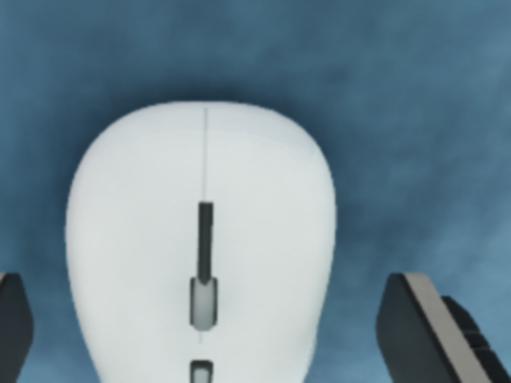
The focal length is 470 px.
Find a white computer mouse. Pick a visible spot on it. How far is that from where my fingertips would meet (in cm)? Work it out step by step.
Where the fingertips would meet: at (204, 284), depth: about 11.8 cm
White computer mouse: at (209, 218), depth: about 8.9 cm
Forward = object depth - fingertip depth = 8.9 - 11.8 = -2.9 cm
Right of the fingertips: about 0.1 cm
Down from the fingertips: about -1.6 cm
Straight-line distance = sqrt(forward^2 + right^2 + down^2) = sqrt((-2.9)^2 + 0.1^2 + (-1.6)^2) = 3.3 cm
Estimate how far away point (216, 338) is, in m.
0.10
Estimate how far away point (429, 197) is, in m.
0.12
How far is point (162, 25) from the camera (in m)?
0.09
